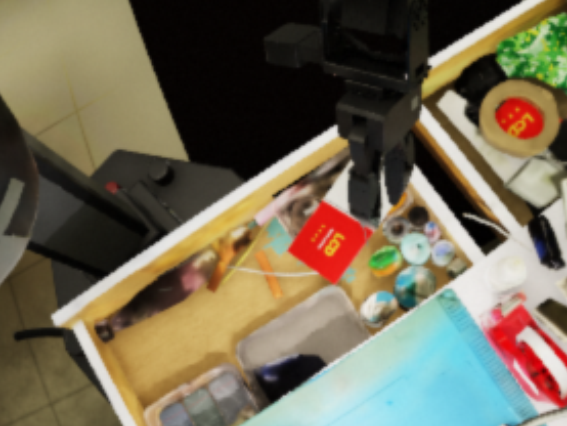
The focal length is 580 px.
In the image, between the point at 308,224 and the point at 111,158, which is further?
the point at 111,158

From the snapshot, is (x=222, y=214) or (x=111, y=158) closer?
(x=222, y=214)

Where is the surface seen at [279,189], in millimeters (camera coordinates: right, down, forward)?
(-6, -34, 845)

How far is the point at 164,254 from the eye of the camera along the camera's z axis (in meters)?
0.815

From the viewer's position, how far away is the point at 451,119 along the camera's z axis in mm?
852

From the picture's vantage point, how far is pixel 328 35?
0.541 meters

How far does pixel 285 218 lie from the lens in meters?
0.848

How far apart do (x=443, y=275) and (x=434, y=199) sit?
4.54 inches

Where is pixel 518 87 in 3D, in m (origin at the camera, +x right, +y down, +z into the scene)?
(0.361, -0.193, 0.830)

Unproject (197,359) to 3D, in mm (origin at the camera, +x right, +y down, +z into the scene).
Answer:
(-131, 216, 845)

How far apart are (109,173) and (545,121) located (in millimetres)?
995

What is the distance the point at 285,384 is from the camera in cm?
79.8

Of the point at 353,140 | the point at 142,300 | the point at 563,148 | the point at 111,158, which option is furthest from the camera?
the point at 111,158

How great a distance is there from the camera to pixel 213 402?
2.667 ft

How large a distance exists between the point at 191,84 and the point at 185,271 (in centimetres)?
98.2

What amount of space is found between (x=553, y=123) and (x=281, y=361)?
53.5 centimetres

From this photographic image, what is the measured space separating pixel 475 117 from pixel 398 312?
0.317 meters

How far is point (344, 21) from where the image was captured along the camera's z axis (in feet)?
1.630

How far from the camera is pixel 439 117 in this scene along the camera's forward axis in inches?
34.25

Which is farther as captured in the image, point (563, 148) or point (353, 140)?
point (563, 148)

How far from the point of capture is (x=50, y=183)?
33.23 inches

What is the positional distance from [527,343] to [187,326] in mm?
491

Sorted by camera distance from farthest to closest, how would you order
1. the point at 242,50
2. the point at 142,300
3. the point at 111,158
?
the point at 242,50 > the point at 111,158 > the point at 142,300
